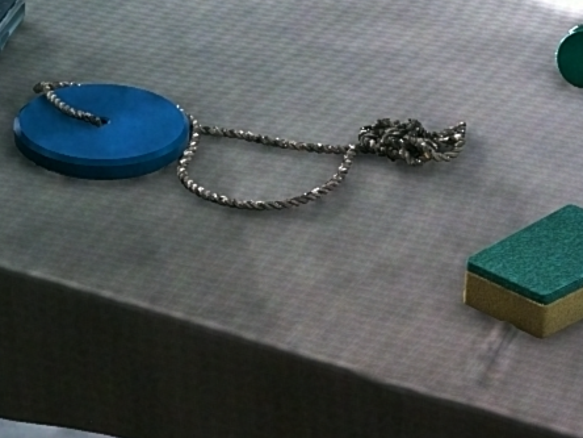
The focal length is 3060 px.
Q: Q: distance between the knotted rope located at (397,141) and the twisted rope cord located at (250,137) in metres? Tell me briefly.
A: roughly 0.09 meters
Q: Give me the range from the camera to the twisted rope cord located at (250,137). Answer in metres. Tell me briefly.
A: 1.86 meters.
Q: I want to know how far the knotted rope located at (397,141) is from the camera. Answer in metres. Tell me briefly.
A: I'd estimate 1.84 meters.
Q: distance from camera to the scouring sponge located at (578,271) in metres? Tell me briefly.
A: The camera is 1.68 meters from the scouring sponge located at (578,271).
Q: What's the range from the camera to point (297,183) in metres? Tell me briefly.
A: 1.82 meters or so.
Q: I'd like the distance from the camera to point (516,119). Answer in metres. Tell me briefly.
A: 1.90 meters, roughly.
